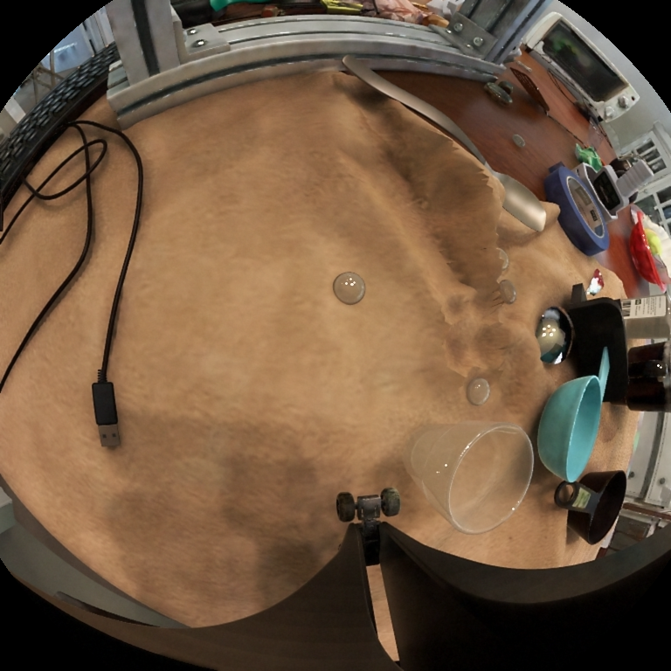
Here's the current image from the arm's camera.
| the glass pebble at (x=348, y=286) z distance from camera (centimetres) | 14.2 |
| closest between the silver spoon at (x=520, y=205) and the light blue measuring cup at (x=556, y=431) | light blue measuring cup |
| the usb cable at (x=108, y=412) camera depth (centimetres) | 11.2 |
